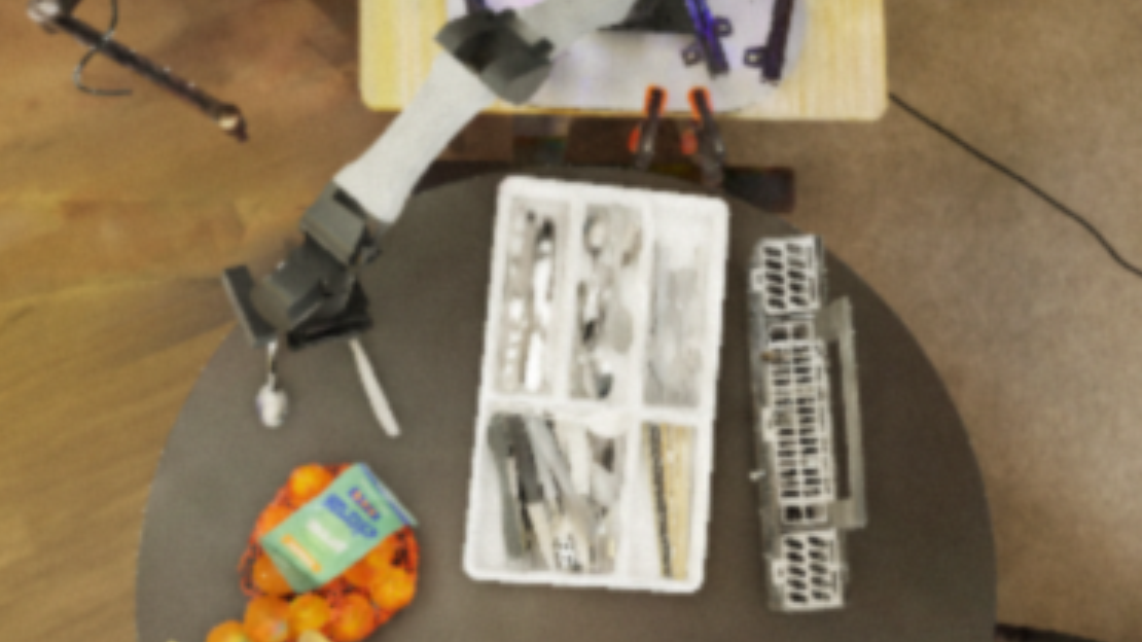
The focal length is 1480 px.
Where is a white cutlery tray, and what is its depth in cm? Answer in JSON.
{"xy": [686, 220], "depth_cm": 192.2}
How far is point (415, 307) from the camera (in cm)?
185.1
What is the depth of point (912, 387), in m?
1.952
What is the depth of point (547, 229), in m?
1.879
